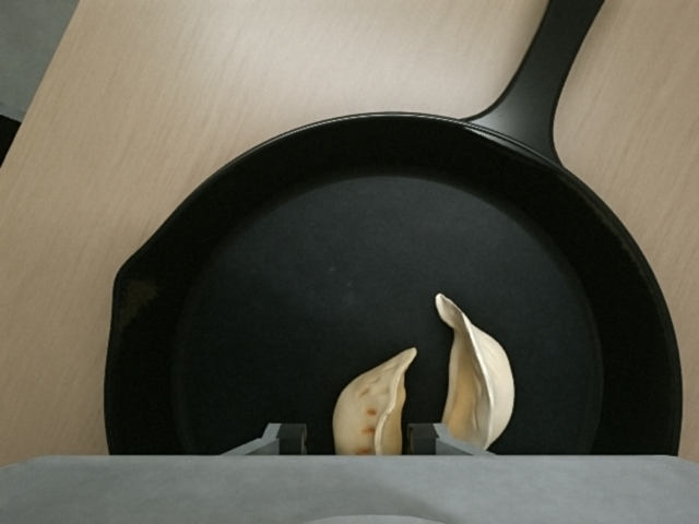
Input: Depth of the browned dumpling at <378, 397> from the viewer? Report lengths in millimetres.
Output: The depth is 176 mm.
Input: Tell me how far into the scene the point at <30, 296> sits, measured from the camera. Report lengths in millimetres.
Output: Approximately 203 mm.
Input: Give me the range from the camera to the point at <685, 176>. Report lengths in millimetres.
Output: It's about 200 mm away.
